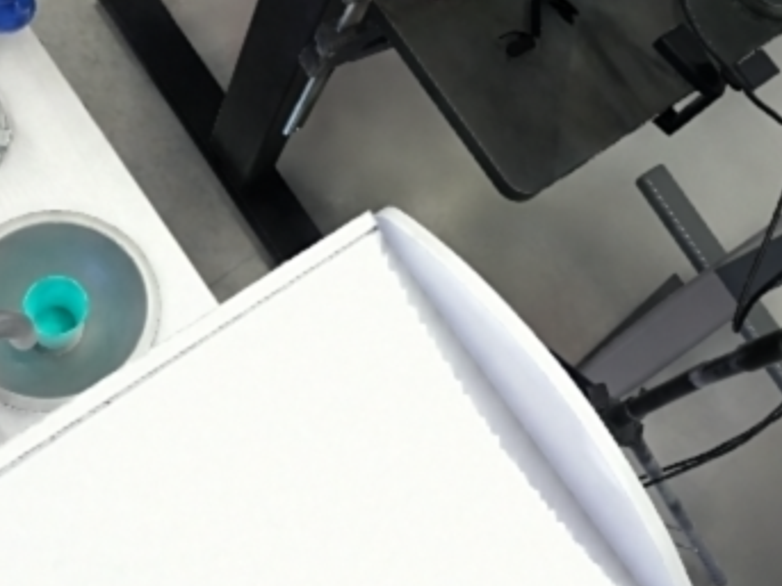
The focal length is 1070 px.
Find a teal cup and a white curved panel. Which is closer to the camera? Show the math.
Teal cup: at (64, 304), depth ≈ 90.4 cm
White curved panel: at (550, 400), depth ≈ 48.7 cm
Comparison: 48.7 < 90.4
Answer: white curved panel
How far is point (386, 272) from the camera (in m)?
0.534
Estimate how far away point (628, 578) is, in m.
0.507
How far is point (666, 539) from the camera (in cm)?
47.9
